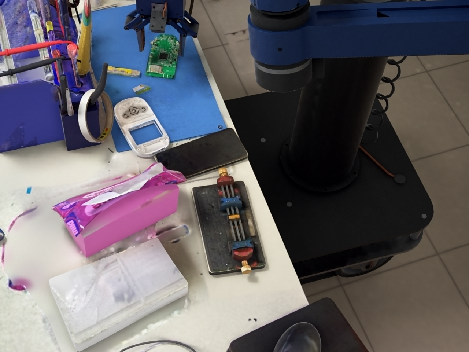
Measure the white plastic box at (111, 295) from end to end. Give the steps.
Actual span ≈ 18.8 cm
Opposite edges: (61, 316), (177, 268)
Span in pixels = √((177 - 61)² + (316 - 268)²) = 126 px
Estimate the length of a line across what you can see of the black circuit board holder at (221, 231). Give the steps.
Actual span ≈ 9.4 cm
Opposite edges: (199, 230), (253, 215)
Span in pixels = √((253 - 199)² + (230 - 215)²) = 56 px
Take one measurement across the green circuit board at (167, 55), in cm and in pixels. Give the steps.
Actual span ≈ 5.5 cm
Opposite edges: (149, 53), (177, 57)
Span in pixels = √((177 - 149)² + (57 - 53)²) = 28 px
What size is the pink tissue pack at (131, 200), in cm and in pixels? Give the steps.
Actual span ≈ 19.9 cm
Opposite edges: (69, 232), (183, 175)
Span in pixels = √((183 - 69)² + (232 - 175)²) = 127 px
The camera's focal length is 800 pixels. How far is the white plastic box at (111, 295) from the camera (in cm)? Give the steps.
Depth = focal length · actual span / span in pixels = 800 · 18.8 / 126 = 119.4 cm
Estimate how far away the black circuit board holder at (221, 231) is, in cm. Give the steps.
Depth = focal length · actual span / span in pixels = 800 · 9.4 / 56 = 134.3 cm
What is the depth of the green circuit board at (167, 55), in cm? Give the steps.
Depth = focal length · actual span / span in pixels = 800 · 5.5 / 28 = 157.1 cm
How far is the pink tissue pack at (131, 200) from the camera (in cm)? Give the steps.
Depth = focal length · actual span / span in pixels = 800 · 19.9 / 127 = 125.4 cm
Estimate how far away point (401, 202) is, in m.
1.910
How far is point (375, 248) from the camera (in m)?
1.945
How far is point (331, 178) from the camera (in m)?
1.884
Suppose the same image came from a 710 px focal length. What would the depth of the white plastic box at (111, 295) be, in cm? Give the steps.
Depth = focal length · actual span / span in pixels = 710 · 18.8 / 126 = 105.9 cm
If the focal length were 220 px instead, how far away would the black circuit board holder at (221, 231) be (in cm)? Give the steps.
Depth = focal length · actual span / span in pixels = 220 · 9.4 / 56 = 36.9 cm
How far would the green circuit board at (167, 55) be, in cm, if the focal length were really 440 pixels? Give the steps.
Depth = focal length · actual span / span in pixels = 440 · 5.5 / 28 = 86.4 cm
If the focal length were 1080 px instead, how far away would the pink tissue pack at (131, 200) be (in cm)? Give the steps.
Depth = focal length · actual span / span in pixels = 1080 · 19.9 / 127 = 169.2 cm
